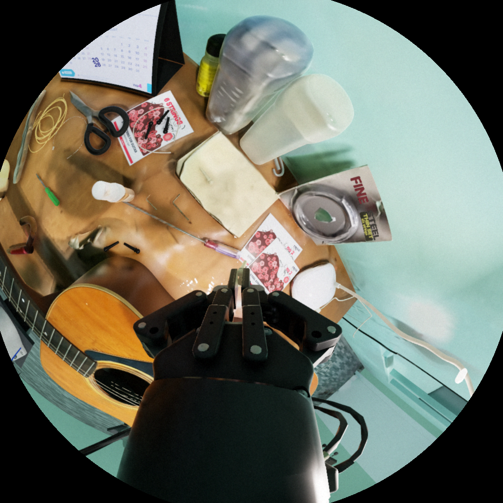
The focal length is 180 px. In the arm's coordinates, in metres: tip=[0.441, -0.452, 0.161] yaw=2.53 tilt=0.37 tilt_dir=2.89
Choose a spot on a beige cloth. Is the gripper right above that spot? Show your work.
Beige cloth: pixel (225, 201)
Spot straight below the gripper: (221, 252)
Offset right in the image: about 0.007 m
Offset up in the image: about 0.075 m
Image right, in the arm's axes = (cos(yaw), sin(yaw)) = (cos(2.53), sin(2.53)) = (-0.819, 0.574)
Image up, in the arm's axes = (-sin(yaw), cos(yaw)) = (-0.574, -0.819)
Move = offset right * image right + offset up * image up = 0.007 * (-0.819, 0.574) + 0.075 * (-0.574, -0.819) = (-0.049, -0.057) m
New position = tip + move = (0.441, -0.452) + (-0.049, -0.057) = (0.392, -0.509) m
Distance to move = sqrt((-0.049)^2 + (-0.057)^2) = 0.075 m
Lined up (within 0.02 m)? 0.075 >= 0.02, so no
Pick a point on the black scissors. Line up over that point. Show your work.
Black scissors: pixel (107, 125)
Spot straight below the gripper: (221, 252)
Offset right in the image: about -0.179 m
Offset up in the image: about 0.208 m
Image right, in the arm's axes = (cos(yaw), sin(yaw)) = (cos(2.53), sin(2.53)) = (-0.819, 0.574)
Image up, in the arm's axes = (-sin(yaw), cos(yaw)) = (-0.574, -0.819)
Move = offset right * image right + offset up * image up = -0.179 * (-0.819, 0.574) + 0.208 * (-0.574, -0.819) = (0.027, -0.273) m
New position = tip + move = (0.441, -0.452) + (0.027, -0.273) = (0.468, -0.725) m
Distance to move = sqrt(0.027^2 + (-0.273)^2) = 0.274 m
Lined up already (within 0.02 m)? 0.274 >= 0.02, so no
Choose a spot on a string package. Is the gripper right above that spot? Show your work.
String package: pixel (130, 147)
Spot straight below the gripper: (221, 252)
Offset right in the image: about -0.137 m
Offset up in the image: about 0.168 m
Image right, in the arm's axes = (cos(yaw), sin(yaw)) = (cos(2.53), sin(2.53)) = (-0.819, 0.574)
Image up, in the arm's axes = (-sin(yaw), cos(yaw)) = (-0.574, -0.819)
Move = offset right * image right + offset up * image up = -0.137 * (-0.819, 0.574) + 0.168 * (-0.574, -0.819) = (0.016, -0.216) m
New position = tip + move = (0.441, -0.452) + (0.016, -0.216) = (0.457, -0.668) m
Distance to move = sqrt(0.016^2 + (-0.216)^2) = 0.217 m
Lined up (within 0.02 m)? 0.217 >= 0.02, so no
